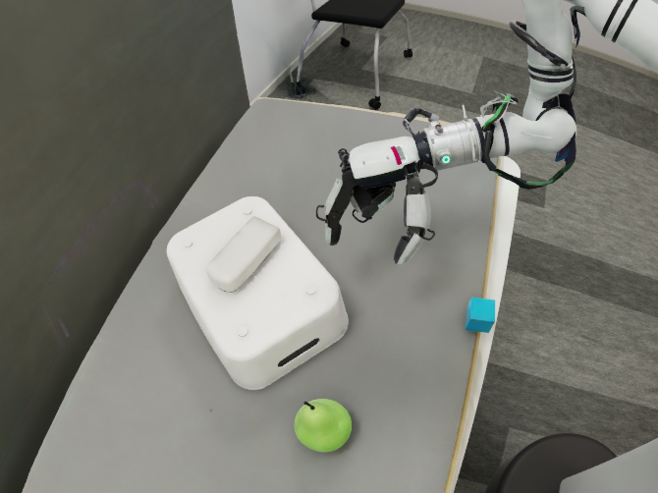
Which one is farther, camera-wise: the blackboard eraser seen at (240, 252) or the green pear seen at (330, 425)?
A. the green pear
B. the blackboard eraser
B. the blackboard eraser
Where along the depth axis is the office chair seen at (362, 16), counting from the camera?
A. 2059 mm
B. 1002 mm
A. 2059 mm
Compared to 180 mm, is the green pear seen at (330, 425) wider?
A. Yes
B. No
B. No
